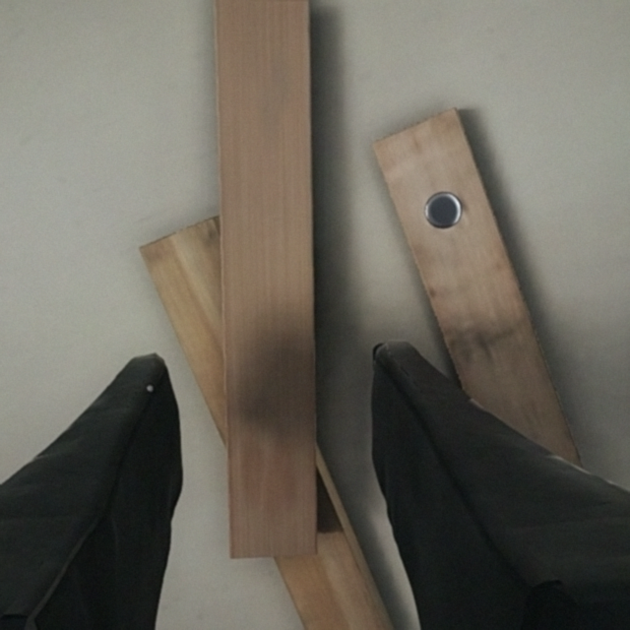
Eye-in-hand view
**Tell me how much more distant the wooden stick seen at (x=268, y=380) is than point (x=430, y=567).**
approximately 48 mm

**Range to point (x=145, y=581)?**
approximately 91 mm

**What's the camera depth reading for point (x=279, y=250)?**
approximately 136 mm

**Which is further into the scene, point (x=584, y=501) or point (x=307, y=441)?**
point (x=307, y=441)

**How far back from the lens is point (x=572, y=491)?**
approximately 72 mm

